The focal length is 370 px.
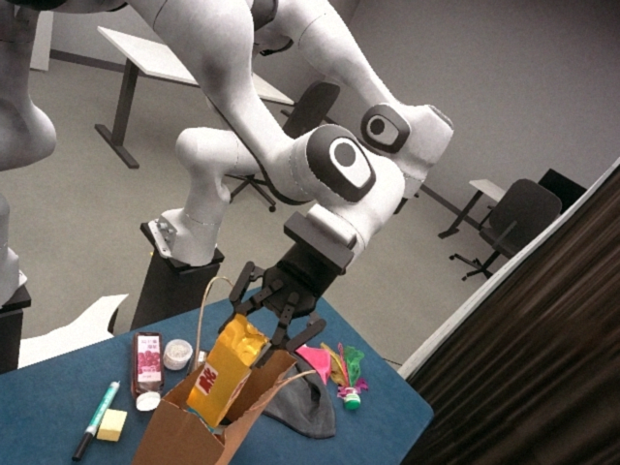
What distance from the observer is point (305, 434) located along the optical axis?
2.652 ft

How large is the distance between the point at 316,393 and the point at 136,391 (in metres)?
0.411

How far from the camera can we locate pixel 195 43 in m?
0.424

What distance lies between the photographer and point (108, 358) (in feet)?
2.487

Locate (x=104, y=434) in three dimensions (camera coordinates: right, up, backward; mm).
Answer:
(-350, -343, -632)

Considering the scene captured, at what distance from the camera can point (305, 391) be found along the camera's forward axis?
2.880ft

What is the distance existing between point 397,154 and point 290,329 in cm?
57.3

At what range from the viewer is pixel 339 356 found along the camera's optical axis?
1055 mm

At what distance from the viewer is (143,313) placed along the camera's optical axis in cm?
120.2

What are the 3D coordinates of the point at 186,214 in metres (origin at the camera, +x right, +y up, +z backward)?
(-0.335, 0.049, -1.009)

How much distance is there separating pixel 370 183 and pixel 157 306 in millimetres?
890

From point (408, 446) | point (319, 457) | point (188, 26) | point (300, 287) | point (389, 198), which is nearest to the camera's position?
point (188, 26)

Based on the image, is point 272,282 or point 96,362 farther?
point 96,362

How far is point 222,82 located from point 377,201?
0.259 metres

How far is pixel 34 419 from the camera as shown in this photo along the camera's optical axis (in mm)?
621

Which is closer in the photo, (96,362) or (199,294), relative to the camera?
(96,362)

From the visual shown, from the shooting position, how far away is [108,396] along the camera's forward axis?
0.684 m
